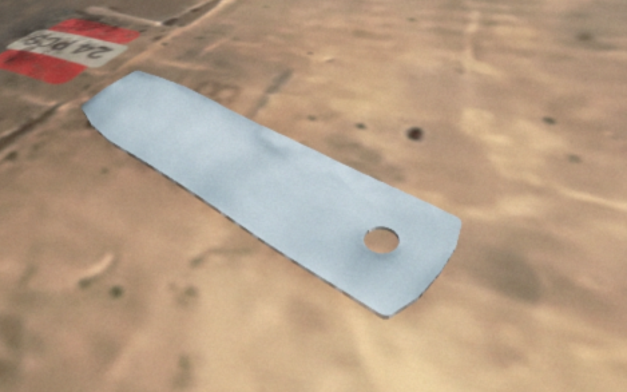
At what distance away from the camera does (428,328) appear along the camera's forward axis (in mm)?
106

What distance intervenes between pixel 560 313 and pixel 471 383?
25mm

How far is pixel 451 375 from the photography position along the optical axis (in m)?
0.100

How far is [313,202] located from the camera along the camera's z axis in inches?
5.07

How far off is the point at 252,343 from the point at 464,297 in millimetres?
46

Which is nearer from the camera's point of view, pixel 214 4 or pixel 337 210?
pixel 337 210

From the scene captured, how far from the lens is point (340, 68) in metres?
0.177

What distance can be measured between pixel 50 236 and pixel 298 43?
0.112 m

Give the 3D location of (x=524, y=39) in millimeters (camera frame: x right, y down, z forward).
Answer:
(70, -52, 179)

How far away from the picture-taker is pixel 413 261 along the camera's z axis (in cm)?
11.5

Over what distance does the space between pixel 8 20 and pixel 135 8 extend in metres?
0.054

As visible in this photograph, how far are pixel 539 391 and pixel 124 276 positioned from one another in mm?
91

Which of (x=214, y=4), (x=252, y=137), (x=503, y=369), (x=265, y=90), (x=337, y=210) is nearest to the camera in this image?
(x=503, y=369)

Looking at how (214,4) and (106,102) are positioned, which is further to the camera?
(214,4)

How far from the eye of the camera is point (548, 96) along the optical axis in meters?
0.159

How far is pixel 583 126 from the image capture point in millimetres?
149

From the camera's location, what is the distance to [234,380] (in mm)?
100

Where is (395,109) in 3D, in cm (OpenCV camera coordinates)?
(2.4, -2.6, 15.9)

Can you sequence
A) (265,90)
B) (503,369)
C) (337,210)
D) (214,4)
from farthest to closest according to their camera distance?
(214,4)
(265,90)
(337,210)
(503,369)

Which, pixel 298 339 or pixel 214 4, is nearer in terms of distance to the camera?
pixel 298 339

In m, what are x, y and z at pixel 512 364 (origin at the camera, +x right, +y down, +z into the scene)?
(0.038, 0.033, 0.101)

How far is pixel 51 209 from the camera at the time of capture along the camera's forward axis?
0.433 ft

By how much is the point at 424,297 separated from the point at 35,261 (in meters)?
0.092
